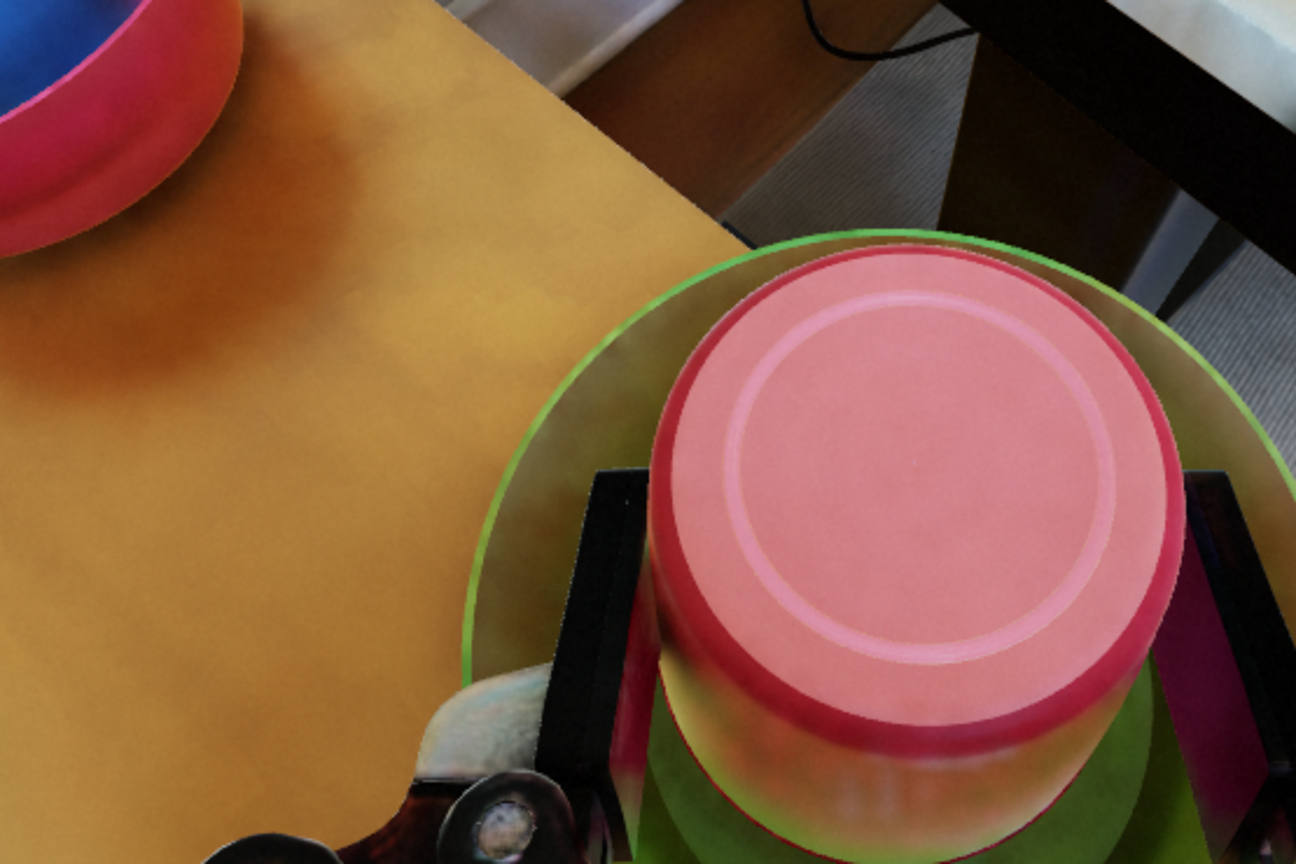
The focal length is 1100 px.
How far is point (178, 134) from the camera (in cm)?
22.3
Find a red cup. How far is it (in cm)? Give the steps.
Position in the image: (939, 426)
Edges: (649, 558), (1180, 558)
Apparent size = 1180 - 649 = 531 px
Real size ≈ 5.2 cm
Distance from the camera = focal length · real size / apparent size = 1100 · 5.2 / 531 = 10.8 cm
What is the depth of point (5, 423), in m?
0.212
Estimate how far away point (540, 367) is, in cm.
21.8
